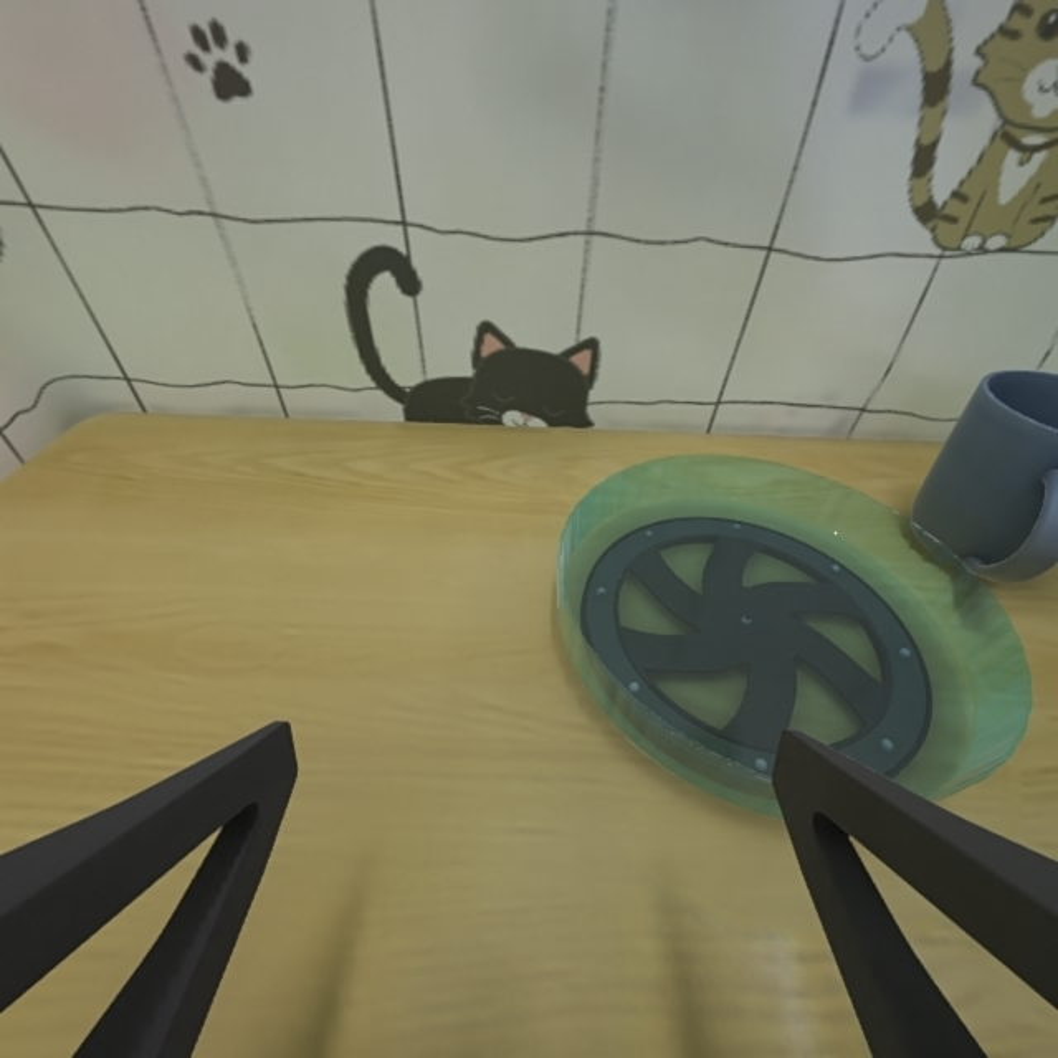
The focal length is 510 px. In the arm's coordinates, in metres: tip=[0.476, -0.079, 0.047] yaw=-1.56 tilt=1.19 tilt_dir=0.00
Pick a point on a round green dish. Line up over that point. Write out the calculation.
Round green dish: pixel (681, 554)
Spot straight below the gripper: (521, 896)
Gap right in the picture ≈ 0.090 m
Gap up in the picture ≈ 0.163 m
Picture right, in the arm's axes = (cos(yaw), sin(yaw)) = (cos(-1.56), sin(-1.56)) = (0.011, -1.000)
Picture up, in the arm's axes = (-sin(yaw), cos(yaw)) = (1.000, 0.011)
Move = gap right × picture right + gap up × picture up = 0.090 × (0.011, -1.000) + 0.163 × (1.000, 0.011) = (0.164, -0.088) m
New position = tip + move = (0.476, -0.079) + (0.164, -0.088) = (0.640, -0.167) m
Length of the move = √(0.164² + (-0.088)²) = 0.186 m
Lined up already (within 0.02 m)? 0.186 ≥ 0.02, so no
